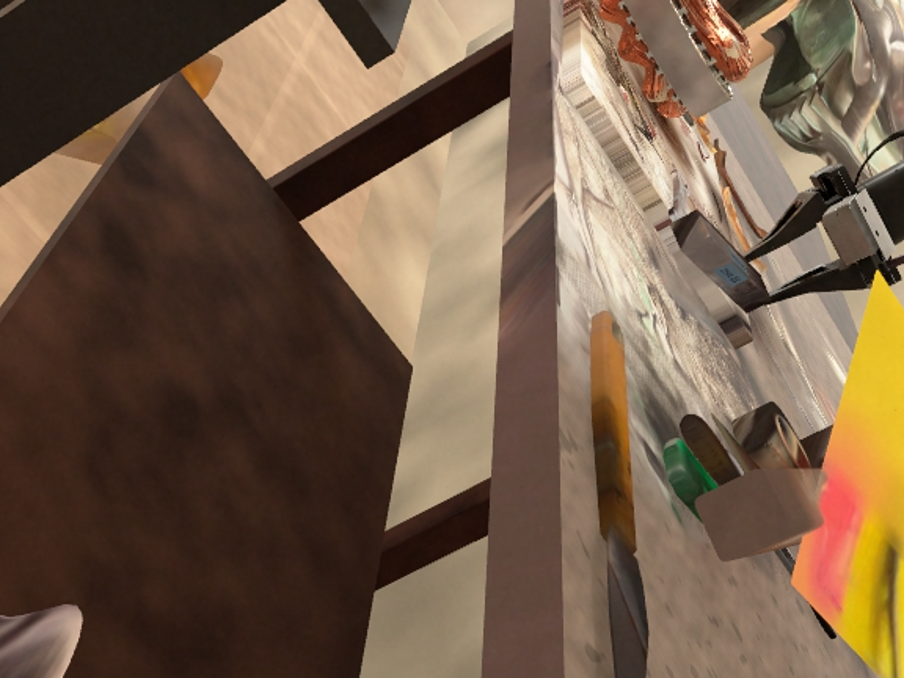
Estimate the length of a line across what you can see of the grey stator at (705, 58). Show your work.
Real span ~ 9.4 cm
Endpoints: (623, 58), (752, 58)
Apparent span = 752 - 623 = 129 px
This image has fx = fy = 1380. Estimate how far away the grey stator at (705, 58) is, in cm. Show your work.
Depth = focal length * real span / apparent span = 1380 * 9.4 / 129 = 100.6 cm
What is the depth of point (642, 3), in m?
0.963
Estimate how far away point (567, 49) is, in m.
0.890
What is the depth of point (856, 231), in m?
1.000
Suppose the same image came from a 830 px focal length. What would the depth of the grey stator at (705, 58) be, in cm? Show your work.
Depth = focal length * real span / apparent span = 830 * 9.4 / 129 = 60.5 cm
